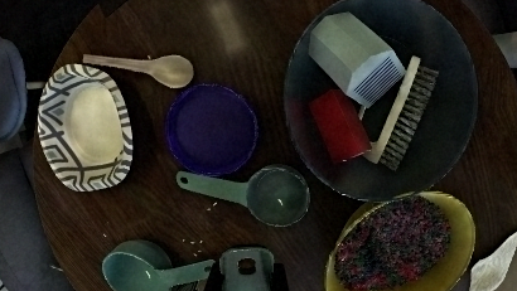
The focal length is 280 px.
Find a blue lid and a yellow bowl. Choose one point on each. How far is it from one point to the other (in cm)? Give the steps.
Blue lid: pixel (207, 136), depth: about 28.6 cm
Yellow bowl: pixel (463, 227), depth: about 23.8 cm
Gap across the image: about 29.2 cm
Depth gap = 28.6 - 23.8 = 4.8 cm
Straight-line distance = sqrt(gap across the image^2 + depth gap^2) = sqrt(29.2^2 + 4.8^2) = 29.6 cm
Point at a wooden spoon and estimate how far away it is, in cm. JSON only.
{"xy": [172, 72], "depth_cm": 26.8}
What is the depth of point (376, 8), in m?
0.192
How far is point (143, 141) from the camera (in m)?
0.297
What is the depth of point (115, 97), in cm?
24.5
